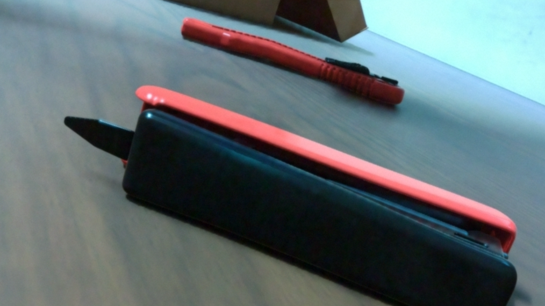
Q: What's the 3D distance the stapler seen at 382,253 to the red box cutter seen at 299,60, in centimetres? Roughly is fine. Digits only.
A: 28
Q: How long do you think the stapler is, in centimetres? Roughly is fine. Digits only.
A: 9
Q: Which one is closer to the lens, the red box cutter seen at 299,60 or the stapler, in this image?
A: stapler
